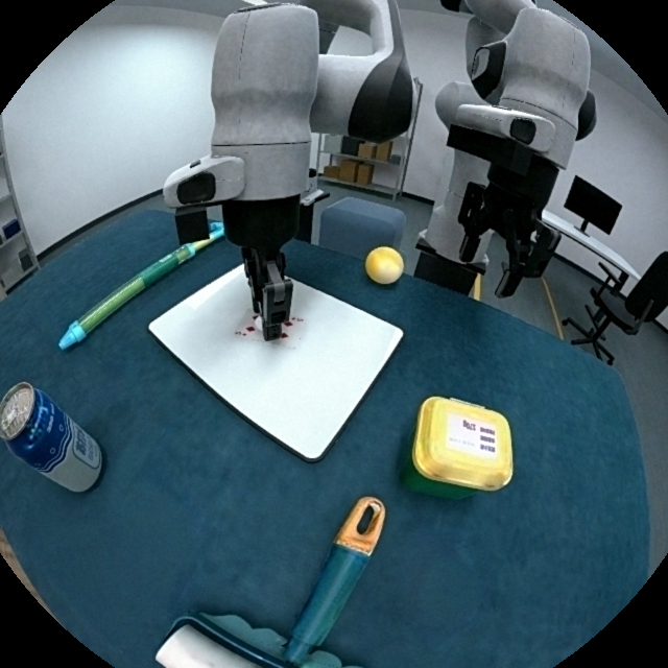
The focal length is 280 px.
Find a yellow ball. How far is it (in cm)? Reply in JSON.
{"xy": [387, 270], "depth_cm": 41.8}
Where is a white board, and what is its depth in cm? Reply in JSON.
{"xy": [327, 378], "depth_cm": 30.2}
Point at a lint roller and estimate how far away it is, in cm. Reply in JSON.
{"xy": [347, 568], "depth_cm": 14.5}
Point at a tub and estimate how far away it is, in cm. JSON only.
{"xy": [462, 456], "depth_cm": 17.4}
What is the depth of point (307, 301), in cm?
39.5
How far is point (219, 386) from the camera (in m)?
0.276
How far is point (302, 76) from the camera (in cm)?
13.6
